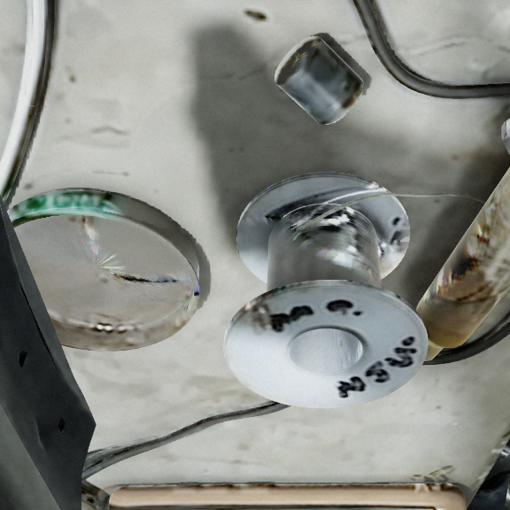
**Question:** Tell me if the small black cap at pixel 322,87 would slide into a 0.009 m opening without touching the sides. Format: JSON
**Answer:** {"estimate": false}

